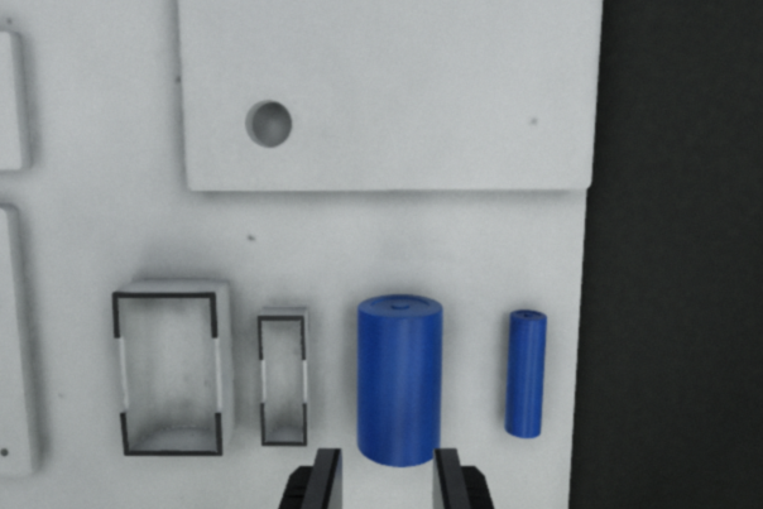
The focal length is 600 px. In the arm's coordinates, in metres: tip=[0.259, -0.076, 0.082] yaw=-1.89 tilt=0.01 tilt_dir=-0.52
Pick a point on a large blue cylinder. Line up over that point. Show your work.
Large blue cylinder: pixel (407, 354)
Spot straight below the gripper: (388, 416)
Offset right in the picture: about 0.007 m
Offset up in the picture: about 0.023 m
Picture right, in the arm's axes = (cos(yaw), sin(yaw)) = (cos(-1.89), sin(-1.89)) = (-0.314, -0.949)
Picture up, in the arm's axes = (-sin(yaw), cos(yaw)) = (0.949, -0.314)
Move = offset right * picture right + offset up * picture up = 0.007 * (-0.314, -0.949) + 0.023 * (0.949, -0.314) = (0.020, -0.014) m
New position = tip + move = (0.259, -0.076) + (0.020, -0.014) = (0.279, -0.090) m
Distance to move = sqrt(0.020^2 + (-0.014)^2) = 0.024 m
Lined up to begin with (within 0.02 m)? 0.024 >= 0.02, so no
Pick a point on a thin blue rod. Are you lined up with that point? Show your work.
Thin blue rod: pixel (533, 329)
Spot straight below the gripper: (388, 416)
Offset right in the picture: about 0.056 m
Offset up in the picture: about 0.027 m
Picture right, in the arm's axes = (cos(yaw), sin(yaw)) = (cos(-1.89), sin(-1.89)) = (-0.314, -0.949)
Picture up, in the arm's axes = (-sin(yaw), cos(yaw)) = (0.949, -0.314)
Move = offset right * picture right + offset up * picture up = 0.056 * (-0.314, -0.949) + 0.027 * (0.949, -0.314) = (0.008, -0.062) m
New position = tip + move = (0.259, -0.076) + (0.008, -0.062) = (0.267, -0.138) m
Distance to move = sqrt(0.008^2 + (-0.062)^2) = 0.063 m
Lined up (within 0.02 m)? 0.063 >= 0.02, so no
